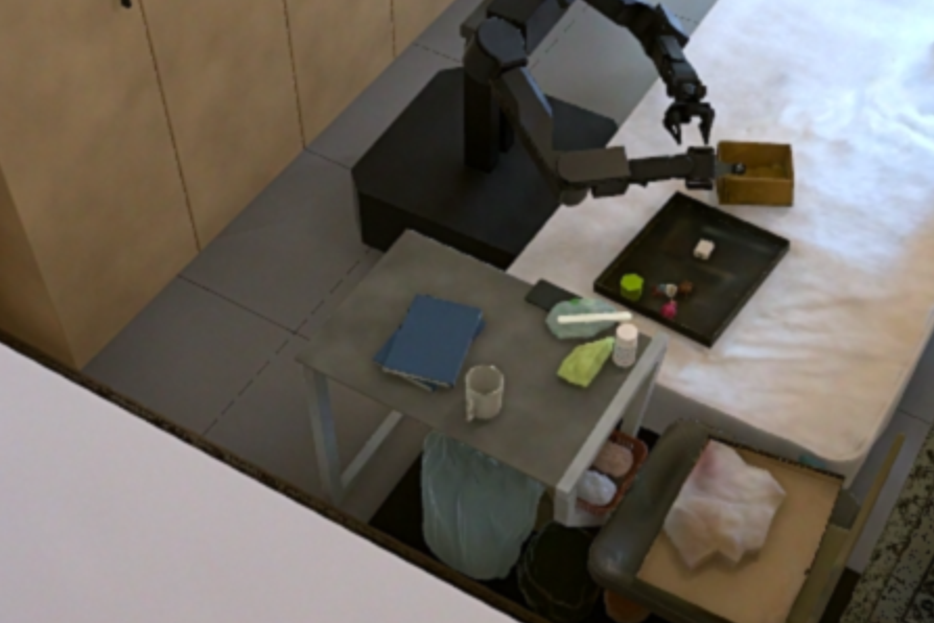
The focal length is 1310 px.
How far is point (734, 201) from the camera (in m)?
3.318
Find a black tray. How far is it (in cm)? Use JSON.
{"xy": [732, 235], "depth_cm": 327.7}
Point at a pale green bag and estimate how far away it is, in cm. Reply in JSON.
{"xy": [577, 306], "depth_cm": 281.1}
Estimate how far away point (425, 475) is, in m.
2.835
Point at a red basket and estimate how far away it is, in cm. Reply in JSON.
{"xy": [611, 504], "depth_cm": 276.3}
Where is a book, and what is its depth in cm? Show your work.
Location: (429, 345)
Endpoints: (401, 327), (466, 353)
Size in pixels = √((466 - 401)² + (353 - 327)²) = 70 px
Real size ≈ 15.1 cm
Distance from the camera = focal length × real size / size in pixels = 1310 × 15.1 / 70 = 282.6 cm
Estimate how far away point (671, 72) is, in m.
3.304
